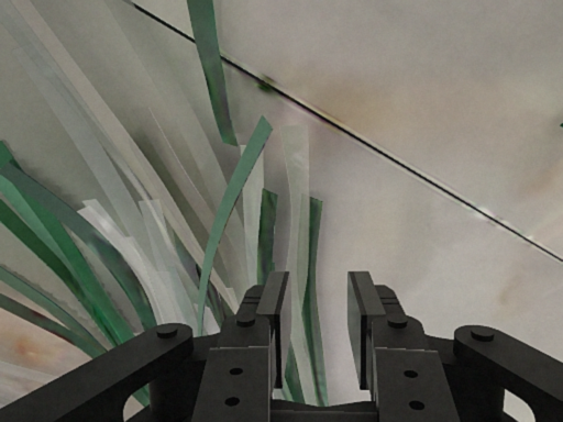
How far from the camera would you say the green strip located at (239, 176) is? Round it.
Roughly 18 centimeters.
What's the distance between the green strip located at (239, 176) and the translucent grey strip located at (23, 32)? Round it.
It's about 9 centimeters.
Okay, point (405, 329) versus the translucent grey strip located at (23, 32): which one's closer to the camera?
Point (405, 329) is in front.
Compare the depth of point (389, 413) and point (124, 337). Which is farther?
Point (124, 337) is the more distant one.
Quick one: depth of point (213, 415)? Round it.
Its depth is about 7 centimeters.
